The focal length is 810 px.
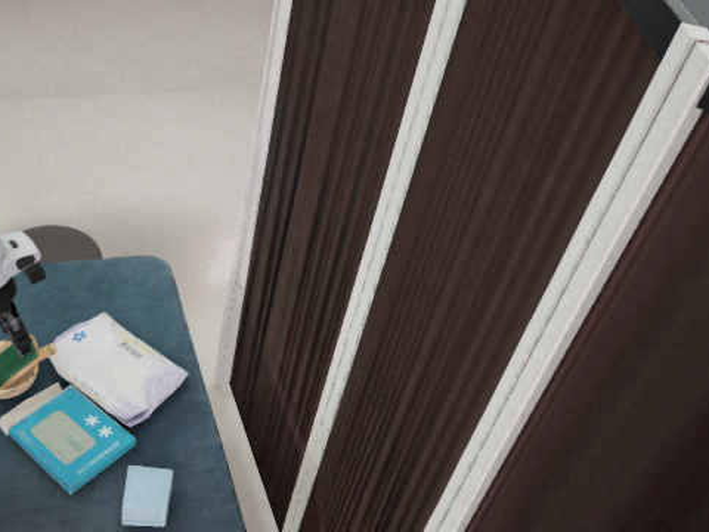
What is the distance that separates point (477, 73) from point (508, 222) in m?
0.246

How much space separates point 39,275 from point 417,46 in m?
0.694

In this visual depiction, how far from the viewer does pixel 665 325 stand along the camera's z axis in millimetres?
622

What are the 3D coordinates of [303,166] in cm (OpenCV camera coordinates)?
(-10.5, -20.4, 166.2)

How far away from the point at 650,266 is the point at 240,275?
1607mm

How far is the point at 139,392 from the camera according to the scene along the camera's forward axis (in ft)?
4.700

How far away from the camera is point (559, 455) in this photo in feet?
2.440

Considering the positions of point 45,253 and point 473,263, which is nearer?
point 473,263

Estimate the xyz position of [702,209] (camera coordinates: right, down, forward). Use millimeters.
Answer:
(235, -39, 562)

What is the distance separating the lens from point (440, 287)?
104.1cm

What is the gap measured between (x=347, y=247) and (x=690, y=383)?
91.0cm

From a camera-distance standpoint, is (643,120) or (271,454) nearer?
(643,120)

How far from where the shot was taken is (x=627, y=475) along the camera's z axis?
2.341 feet

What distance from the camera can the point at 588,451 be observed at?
0.722 m

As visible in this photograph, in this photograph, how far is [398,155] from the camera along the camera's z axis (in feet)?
4.156

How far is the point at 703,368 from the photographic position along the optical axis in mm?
623

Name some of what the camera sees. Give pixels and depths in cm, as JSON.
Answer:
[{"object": "tissue packet", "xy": [121, 371], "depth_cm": 145.1}, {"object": "light blue cube", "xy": [142, 498], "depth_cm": 126.5}]

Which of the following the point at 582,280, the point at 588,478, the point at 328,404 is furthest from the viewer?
the point at 328,404
